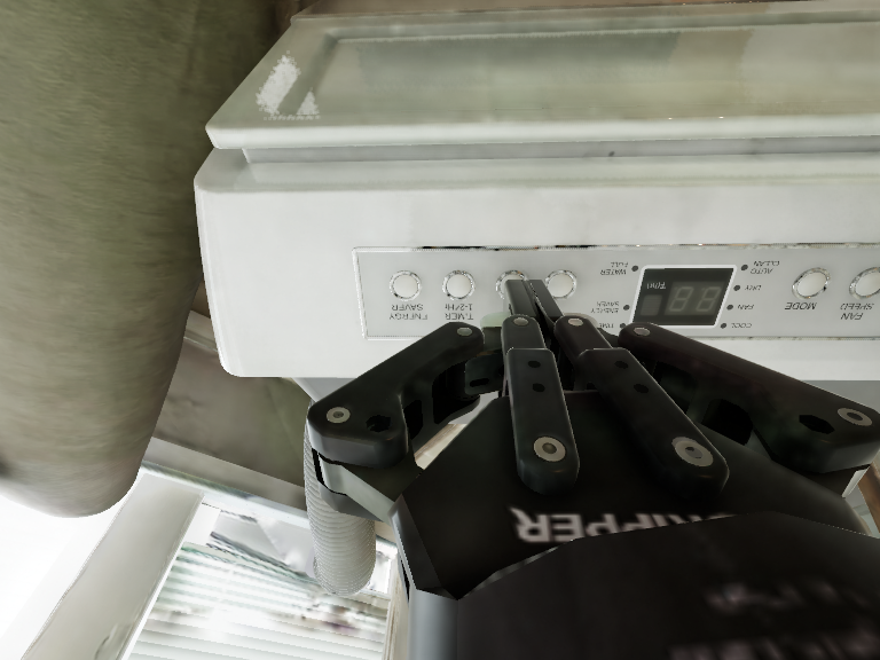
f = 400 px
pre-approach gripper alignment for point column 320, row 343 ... 0.10 metres to the left; 0.04 metres down
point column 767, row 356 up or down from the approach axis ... down
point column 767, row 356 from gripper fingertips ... 0.14 metres
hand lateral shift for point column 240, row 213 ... 0.13 metres to the left
